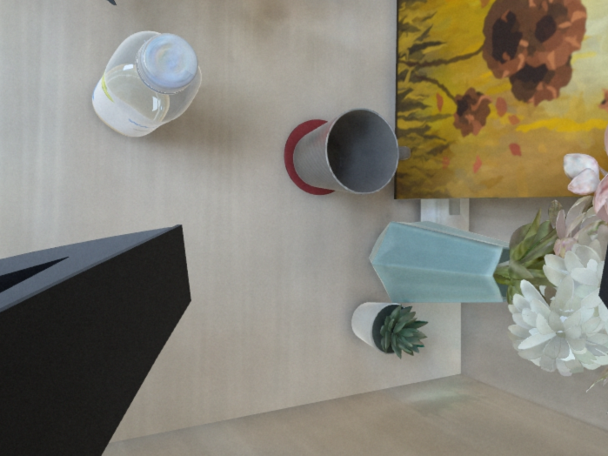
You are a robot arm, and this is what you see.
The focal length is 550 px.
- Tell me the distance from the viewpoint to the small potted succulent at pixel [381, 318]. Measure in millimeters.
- 624 mm
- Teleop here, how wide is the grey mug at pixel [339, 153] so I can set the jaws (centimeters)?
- 10.8 cm
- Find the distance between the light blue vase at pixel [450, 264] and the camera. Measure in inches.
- 21.8 in
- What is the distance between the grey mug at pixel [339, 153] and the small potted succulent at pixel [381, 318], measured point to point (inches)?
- 7.8 in
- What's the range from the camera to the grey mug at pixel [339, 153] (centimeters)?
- 65.4 cm
